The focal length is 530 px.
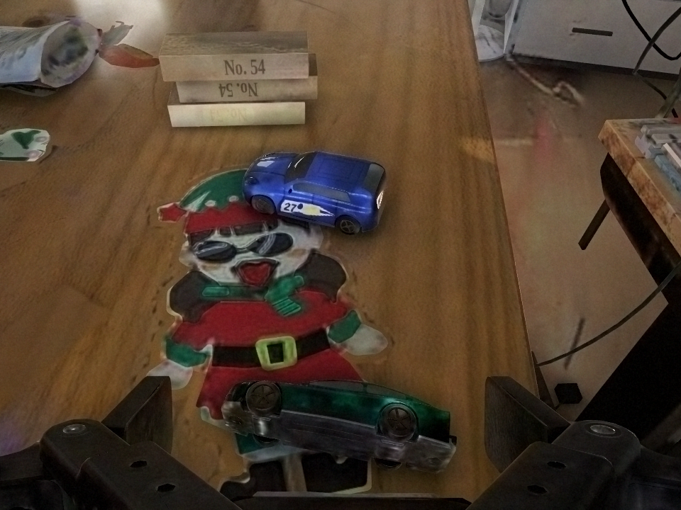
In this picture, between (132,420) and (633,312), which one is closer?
(132,420)

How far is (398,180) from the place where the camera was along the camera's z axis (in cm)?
27.2

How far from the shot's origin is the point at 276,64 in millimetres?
271

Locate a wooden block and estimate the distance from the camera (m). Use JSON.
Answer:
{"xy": [200, 61], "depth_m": 0.266}

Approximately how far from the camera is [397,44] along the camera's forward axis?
37.0 cm

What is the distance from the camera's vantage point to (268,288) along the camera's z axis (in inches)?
8.72

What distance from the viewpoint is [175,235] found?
240mm

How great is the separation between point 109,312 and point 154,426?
0.098 meters

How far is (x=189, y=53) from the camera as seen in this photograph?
0.867 feet

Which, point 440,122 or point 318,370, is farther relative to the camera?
point 440,122

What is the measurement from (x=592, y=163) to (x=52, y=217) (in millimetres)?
1878

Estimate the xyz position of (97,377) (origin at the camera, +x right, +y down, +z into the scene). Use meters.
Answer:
(-0.089, 0.045, 0.190)

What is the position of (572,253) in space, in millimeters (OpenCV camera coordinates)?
(645, -3, 1543)

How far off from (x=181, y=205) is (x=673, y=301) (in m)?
0.629

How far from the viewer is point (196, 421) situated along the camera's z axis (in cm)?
18.1

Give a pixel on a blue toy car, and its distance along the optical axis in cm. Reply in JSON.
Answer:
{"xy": [291, 177], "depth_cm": 23.8}

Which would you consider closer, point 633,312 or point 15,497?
point 15,497

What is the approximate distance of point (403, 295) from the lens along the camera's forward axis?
22.2cm

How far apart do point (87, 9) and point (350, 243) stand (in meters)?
0.311
